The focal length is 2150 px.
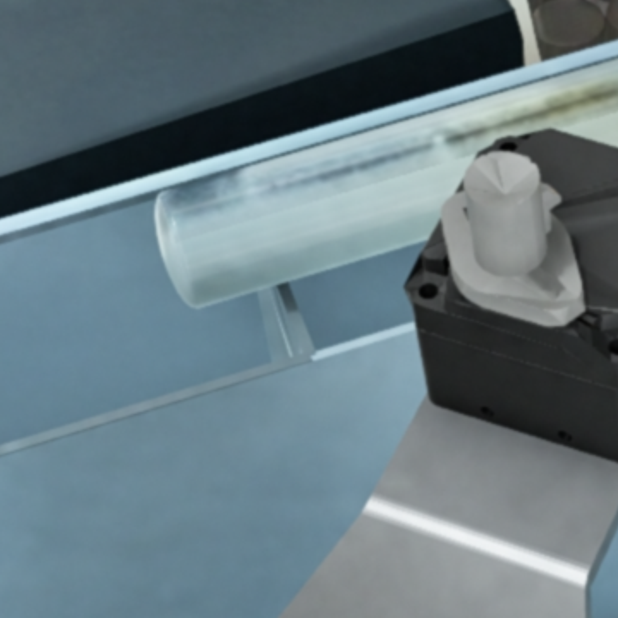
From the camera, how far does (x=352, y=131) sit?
13.25 inches

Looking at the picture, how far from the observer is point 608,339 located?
21.4 cm

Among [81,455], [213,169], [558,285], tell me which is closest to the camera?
[558,285]

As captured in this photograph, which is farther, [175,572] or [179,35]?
[179,35]

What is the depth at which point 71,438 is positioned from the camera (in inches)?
12.04

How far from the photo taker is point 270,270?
30.9cm

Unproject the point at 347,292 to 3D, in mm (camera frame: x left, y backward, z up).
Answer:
(-7, -362, 3)

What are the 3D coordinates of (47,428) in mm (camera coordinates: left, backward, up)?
(44, -364, -20)

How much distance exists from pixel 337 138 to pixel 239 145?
0.145 feet

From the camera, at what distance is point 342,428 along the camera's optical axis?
32.2cm

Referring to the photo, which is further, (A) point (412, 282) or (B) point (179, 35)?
(B) point (179, 35)

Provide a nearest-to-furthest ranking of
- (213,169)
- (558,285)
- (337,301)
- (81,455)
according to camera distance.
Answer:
1. (558,285)
2. (81,455)
3. (213,169)
4. (337,301)

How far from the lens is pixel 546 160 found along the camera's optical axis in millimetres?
228

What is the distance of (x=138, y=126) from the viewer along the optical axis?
368mm

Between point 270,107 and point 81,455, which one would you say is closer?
point 81,455

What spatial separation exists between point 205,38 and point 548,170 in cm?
16.4

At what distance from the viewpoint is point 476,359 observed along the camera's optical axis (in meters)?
0.224

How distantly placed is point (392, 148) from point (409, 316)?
66 millimetres

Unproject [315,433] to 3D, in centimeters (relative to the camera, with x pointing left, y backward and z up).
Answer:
(-0.1, -32.1, -1.9)

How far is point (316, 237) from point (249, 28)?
0.085m

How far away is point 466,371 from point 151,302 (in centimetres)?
13.1

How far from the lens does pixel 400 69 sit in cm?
37.8
